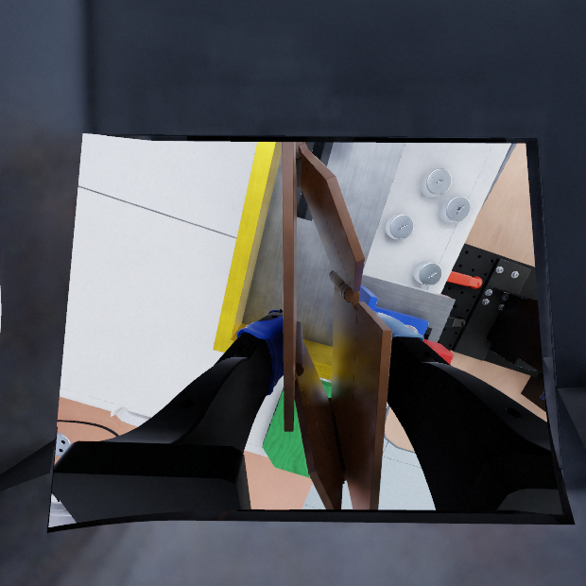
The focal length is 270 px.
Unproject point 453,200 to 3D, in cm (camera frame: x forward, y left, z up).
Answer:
(26.1, -15.5, 8.9)

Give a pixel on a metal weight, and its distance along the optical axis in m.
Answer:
[431,269], 0.276 m

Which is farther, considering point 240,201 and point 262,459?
point 262,459

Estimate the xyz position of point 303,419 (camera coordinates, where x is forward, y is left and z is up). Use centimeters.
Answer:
(10.6, -0.4, -5.0)

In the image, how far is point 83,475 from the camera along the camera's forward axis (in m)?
0.040

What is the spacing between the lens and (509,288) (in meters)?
0.471

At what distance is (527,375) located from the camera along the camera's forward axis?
530mm

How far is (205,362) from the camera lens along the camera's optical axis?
0.324 metres

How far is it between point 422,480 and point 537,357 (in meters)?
1.520

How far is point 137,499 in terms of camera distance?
0.141 feet

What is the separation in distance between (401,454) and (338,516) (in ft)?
5.818

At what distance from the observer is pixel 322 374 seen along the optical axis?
0.698 ft

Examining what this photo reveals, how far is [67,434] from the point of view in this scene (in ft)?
2.035

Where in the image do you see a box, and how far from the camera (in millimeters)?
[353,411], 117 millimeters

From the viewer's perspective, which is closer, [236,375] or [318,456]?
[236,375]

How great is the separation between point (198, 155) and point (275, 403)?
29.2 centimetres

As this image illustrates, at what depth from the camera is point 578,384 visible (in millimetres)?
20

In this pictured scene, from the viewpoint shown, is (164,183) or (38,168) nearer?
(38,168)

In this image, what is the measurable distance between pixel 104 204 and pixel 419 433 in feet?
1.124
